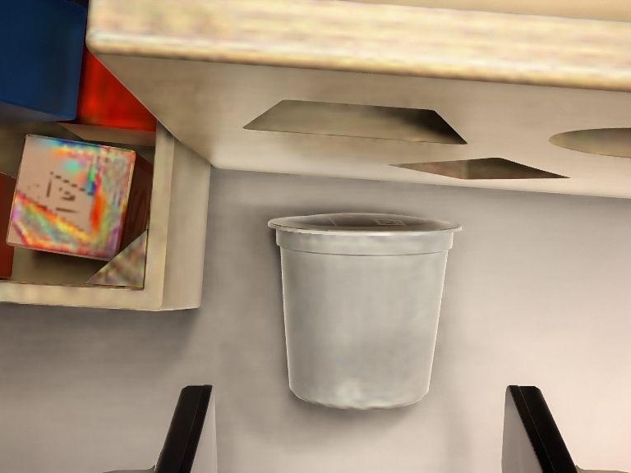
less depth (the point at column 435, row 271 vs the point at column 210, row 383): the point at column 435, row 271
less depth (the small grey cup near column 382, row 300 vs the point at column 129, row 357): the small grey cup near column 382, row 300
less depth (the point at column 570, row 1 vs the block near column 48, row 204): the point at column 570, row 1
less depth (the point at column 382, row 185 vs the point at column 579, row 170): the point at column 579, row 170
the point at column 336, row 360 z-depth: 23.2 centimetres
